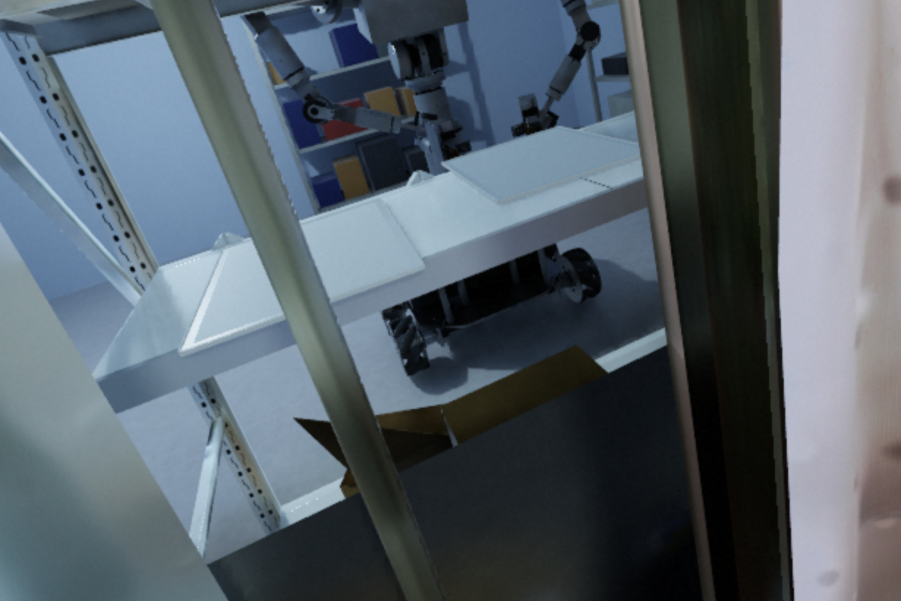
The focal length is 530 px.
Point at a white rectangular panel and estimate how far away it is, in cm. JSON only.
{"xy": [510, 161], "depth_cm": 105.8}
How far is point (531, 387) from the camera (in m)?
0.80
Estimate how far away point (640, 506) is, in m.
0.72
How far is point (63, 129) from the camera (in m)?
0.84
